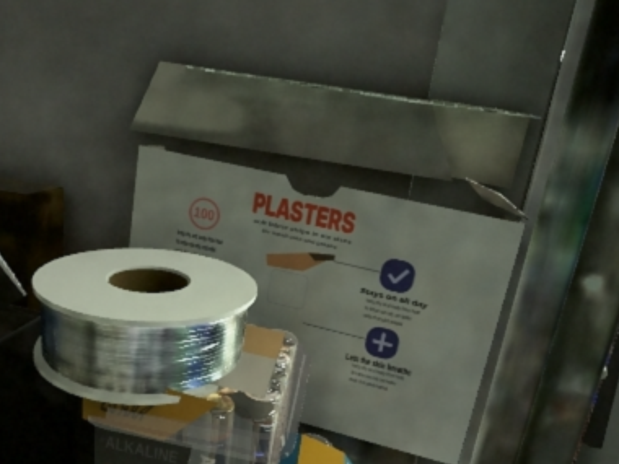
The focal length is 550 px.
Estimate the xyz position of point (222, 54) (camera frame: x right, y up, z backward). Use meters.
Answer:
(-0.039, 0.077, -0.243)

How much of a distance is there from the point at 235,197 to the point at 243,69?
6.4 cm

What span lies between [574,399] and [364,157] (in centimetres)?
12.6

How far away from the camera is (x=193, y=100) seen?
23.7 cm

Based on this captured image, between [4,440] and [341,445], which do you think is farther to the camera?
[341,445]

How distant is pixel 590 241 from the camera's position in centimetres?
21.6

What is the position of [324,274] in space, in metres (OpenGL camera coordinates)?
(0.005, -0.017, -0.215)

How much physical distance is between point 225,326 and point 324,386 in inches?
3.88

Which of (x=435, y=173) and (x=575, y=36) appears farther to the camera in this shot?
(x=435, y=173)

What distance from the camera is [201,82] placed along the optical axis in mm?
235

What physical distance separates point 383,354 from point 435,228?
52mm

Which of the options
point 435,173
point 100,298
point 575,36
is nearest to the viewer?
point 100,298

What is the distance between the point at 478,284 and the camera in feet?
0.687

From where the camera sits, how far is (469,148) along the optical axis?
0.229 metres

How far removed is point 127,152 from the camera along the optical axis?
25.8 centimetres

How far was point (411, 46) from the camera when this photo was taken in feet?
0.760

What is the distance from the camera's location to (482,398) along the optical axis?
0.232 metres
